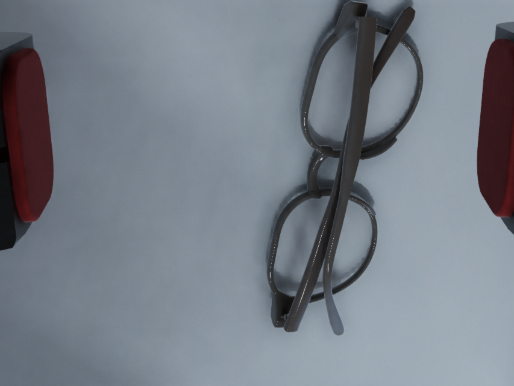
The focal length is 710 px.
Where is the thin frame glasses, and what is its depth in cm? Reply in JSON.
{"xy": [361, 88], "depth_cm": 25.9}
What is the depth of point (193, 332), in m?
0.325
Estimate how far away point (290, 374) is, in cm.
35.2
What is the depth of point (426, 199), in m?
0.326
